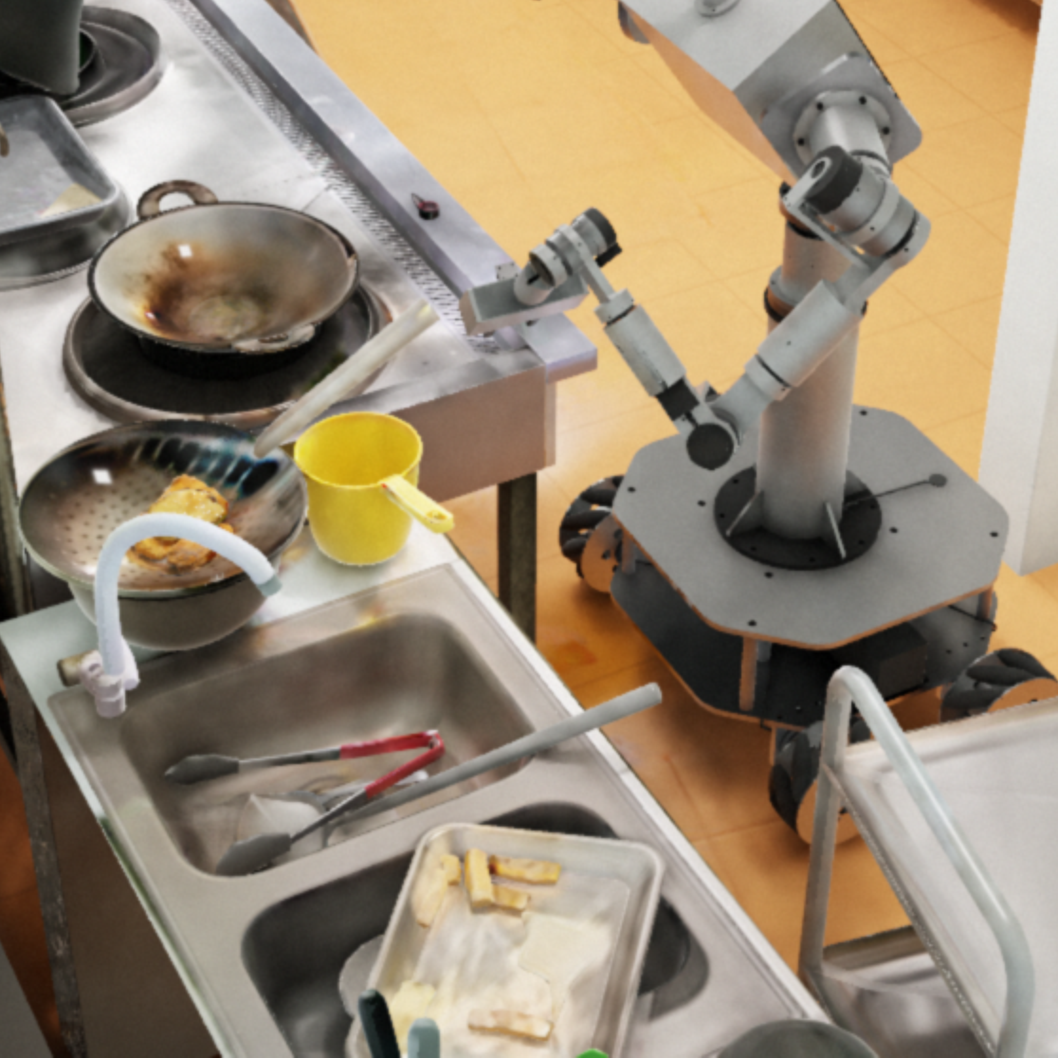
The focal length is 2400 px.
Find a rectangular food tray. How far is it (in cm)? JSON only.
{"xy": [605, 947], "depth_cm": 236.6}
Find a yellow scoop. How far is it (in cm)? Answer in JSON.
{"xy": [382, 510], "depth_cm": 277.1}
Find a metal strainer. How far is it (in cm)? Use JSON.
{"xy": [78, 499], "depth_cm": 269.8}
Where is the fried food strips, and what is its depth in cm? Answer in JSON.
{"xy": [482, 867], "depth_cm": 244.9}
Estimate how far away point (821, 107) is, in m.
2.860
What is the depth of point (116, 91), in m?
3.643
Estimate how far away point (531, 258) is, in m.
2.738
